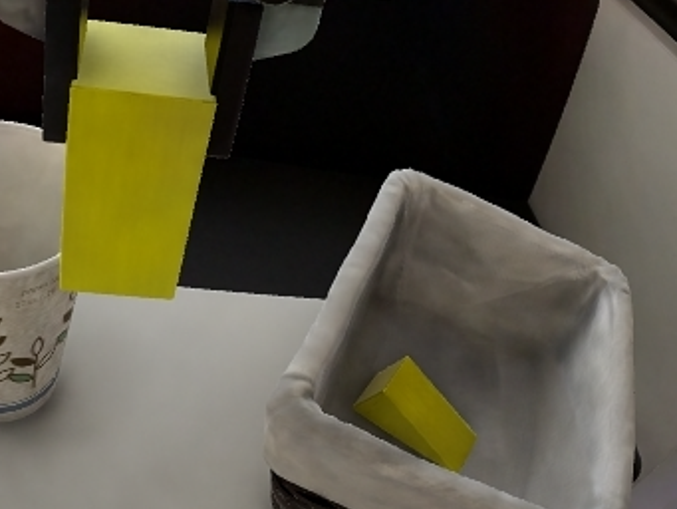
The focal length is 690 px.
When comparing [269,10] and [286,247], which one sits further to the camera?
[286,247]

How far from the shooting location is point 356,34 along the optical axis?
82.7 cm

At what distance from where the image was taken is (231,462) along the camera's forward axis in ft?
1.011

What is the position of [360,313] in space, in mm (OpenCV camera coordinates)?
(12, 32, 376)

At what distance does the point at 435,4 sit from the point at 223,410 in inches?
25.65

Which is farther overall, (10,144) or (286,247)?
(286,247)

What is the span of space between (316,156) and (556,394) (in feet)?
2.055

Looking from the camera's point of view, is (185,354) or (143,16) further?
(143,16)

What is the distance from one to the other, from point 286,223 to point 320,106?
16.4 cm

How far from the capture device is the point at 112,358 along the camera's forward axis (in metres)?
0.327

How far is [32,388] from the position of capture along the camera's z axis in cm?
27.1

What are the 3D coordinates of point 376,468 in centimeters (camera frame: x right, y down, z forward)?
(1.4, 7.2, 22.7)

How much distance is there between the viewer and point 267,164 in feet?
2.974

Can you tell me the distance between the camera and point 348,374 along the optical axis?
13.88 inches

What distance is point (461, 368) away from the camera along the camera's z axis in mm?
382

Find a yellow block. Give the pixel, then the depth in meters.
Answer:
(149, 86), 0.129 meters

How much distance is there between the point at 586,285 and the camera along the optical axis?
0.360 metres

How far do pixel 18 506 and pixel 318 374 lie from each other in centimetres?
13.9
